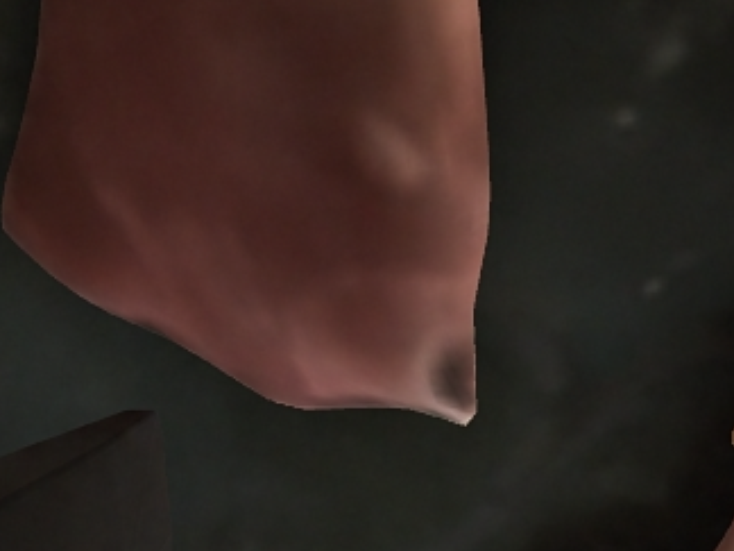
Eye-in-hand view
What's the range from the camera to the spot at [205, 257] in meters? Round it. 0.12 m
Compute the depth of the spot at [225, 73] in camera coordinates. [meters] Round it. 0.11 m
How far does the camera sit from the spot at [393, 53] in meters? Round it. 0.10 m
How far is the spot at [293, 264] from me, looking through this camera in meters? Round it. 0.11 m
